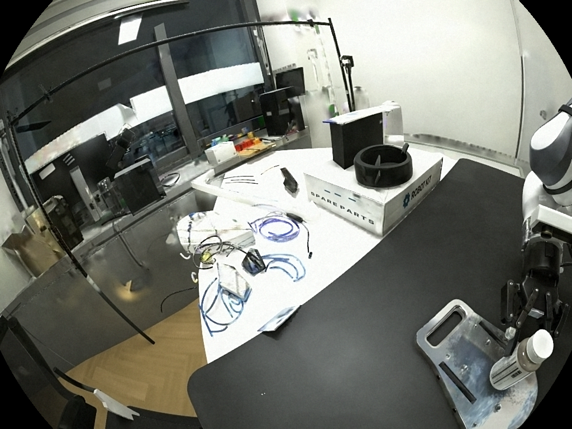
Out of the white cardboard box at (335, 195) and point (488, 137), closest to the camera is the white cardboard box at (335, 195).
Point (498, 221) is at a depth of 42.5cm.
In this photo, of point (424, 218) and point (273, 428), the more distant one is point (424, 218).
